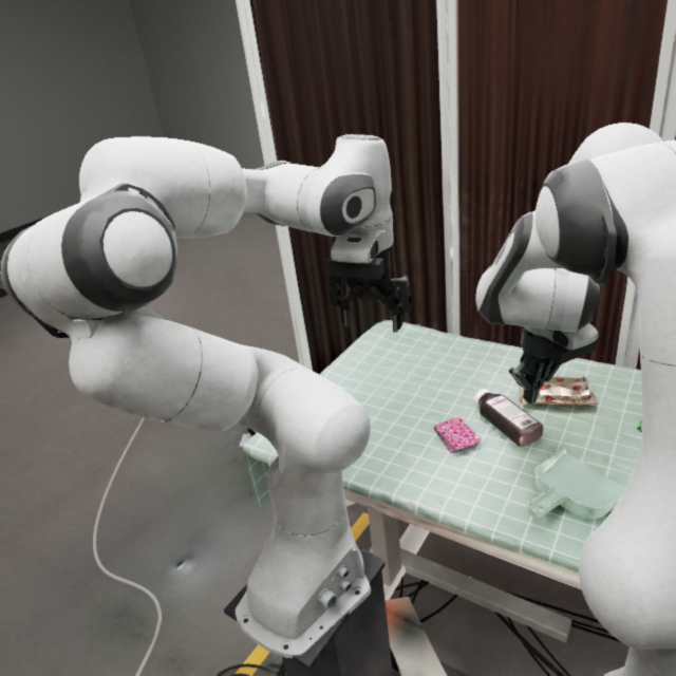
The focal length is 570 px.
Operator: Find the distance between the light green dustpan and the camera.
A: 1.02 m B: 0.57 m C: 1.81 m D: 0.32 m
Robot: A: 1.02 m
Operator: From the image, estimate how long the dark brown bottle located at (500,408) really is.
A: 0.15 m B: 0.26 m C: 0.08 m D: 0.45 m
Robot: A: 0.15 m
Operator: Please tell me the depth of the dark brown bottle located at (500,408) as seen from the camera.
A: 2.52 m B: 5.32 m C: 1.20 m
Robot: C: 1.20 m
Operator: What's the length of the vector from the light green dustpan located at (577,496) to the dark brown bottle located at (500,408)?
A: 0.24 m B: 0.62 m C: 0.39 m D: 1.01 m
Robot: A: 0.24 m
